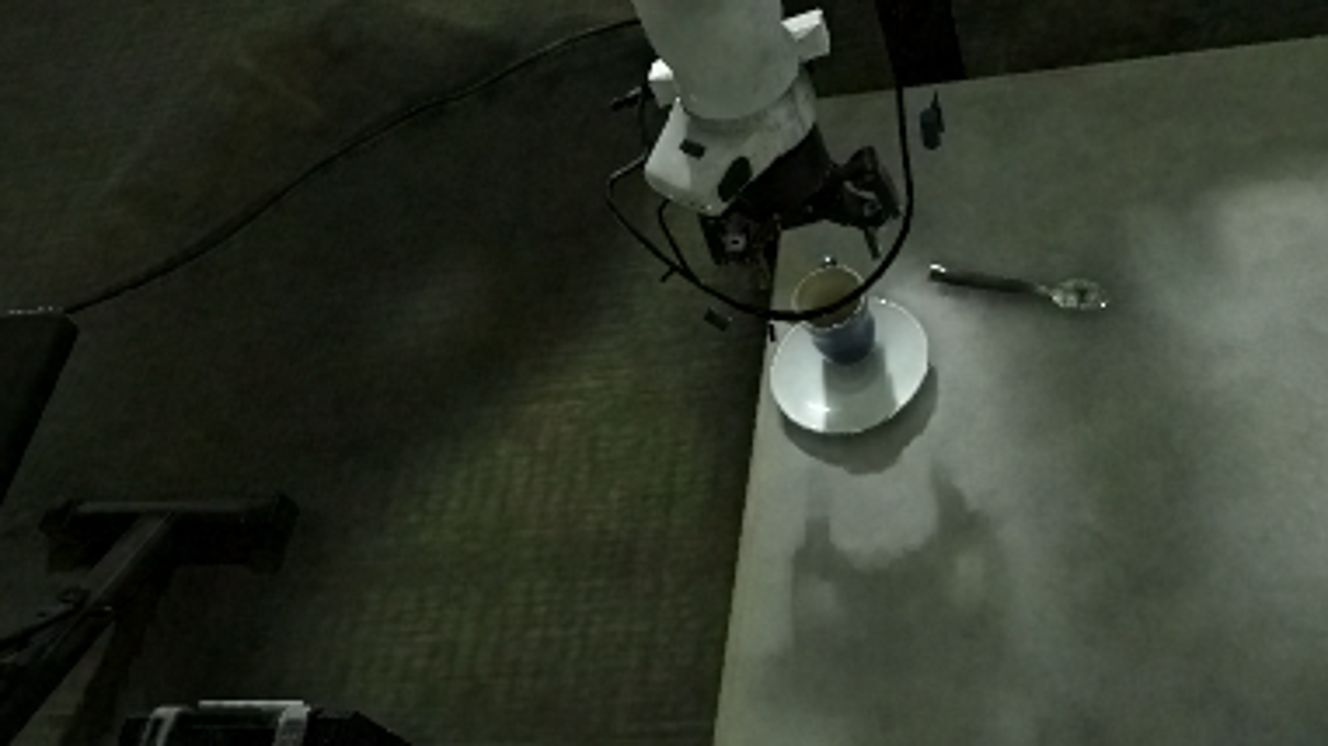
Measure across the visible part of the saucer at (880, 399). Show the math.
Physical size ≈ 13.8 cm
Edge pixels: (774, 396), (926, 345)
Size in the image = √((926 − 774)² + (396 − 345)²) = 160 px
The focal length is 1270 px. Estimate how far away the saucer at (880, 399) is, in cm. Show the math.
Depth = focal length × physical size / size in the image = 1270 × 13.8 / 160 = 109.5 cm
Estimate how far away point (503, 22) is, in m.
2.22
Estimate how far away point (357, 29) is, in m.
2.31
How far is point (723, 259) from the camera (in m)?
1.00
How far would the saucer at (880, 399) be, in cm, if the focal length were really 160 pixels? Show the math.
Depth = focal length × physical size / size in the image = 160 × 13.8 / 160 = 13.8 cm
